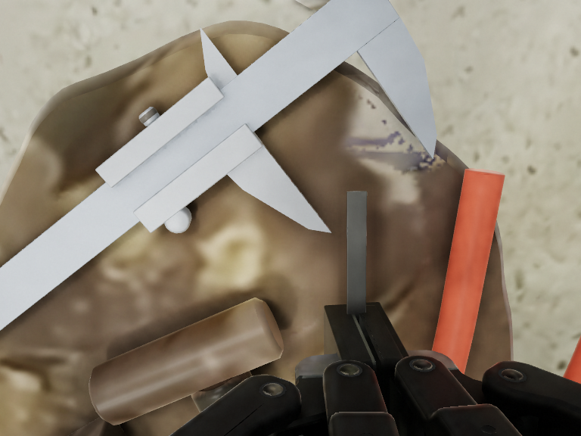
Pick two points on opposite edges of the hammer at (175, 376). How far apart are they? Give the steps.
Physical size ≈ 6.4 cm
Opposite edges: (96, 411), (280, 332)
Size in pixels = √((280 − 96)² + (411 − 332)²) = 200 px
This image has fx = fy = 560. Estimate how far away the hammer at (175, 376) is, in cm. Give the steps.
Depth = focal length × physical size / size in pixels = 560 × 6.4 / 200 = 17.9 cm
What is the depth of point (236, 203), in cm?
18.1
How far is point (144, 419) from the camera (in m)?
0.203
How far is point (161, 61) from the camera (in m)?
0.169
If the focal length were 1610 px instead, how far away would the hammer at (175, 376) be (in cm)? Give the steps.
Depth = focal length × physical size / size in pixels = 1610 × 6.4 / 200 = 51.5 cm
